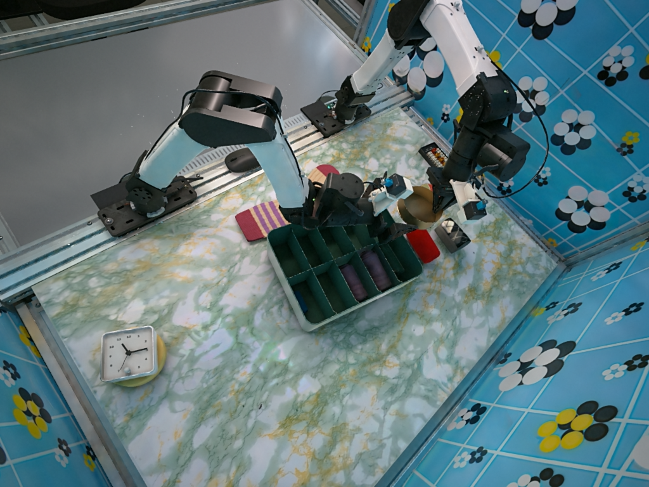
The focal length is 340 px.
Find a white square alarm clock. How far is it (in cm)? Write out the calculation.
Position in the image: (129, 354)
Endpoints: (124, 329), (131, 378)
Size in the image = sqrt((131 - 124)^2 + (378 - 329)^2) = 49 px
Physical size ≈ 8.4 cm
Depth = focal length * physical size / size in the image = 340 * 8.4 / 49 = 58.3 cm
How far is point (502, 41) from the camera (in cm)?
89.8
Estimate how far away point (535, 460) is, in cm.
49.6
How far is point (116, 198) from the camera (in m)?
0.76
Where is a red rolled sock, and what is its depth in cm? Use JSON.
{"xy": [426, 246], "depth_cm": 85.4}
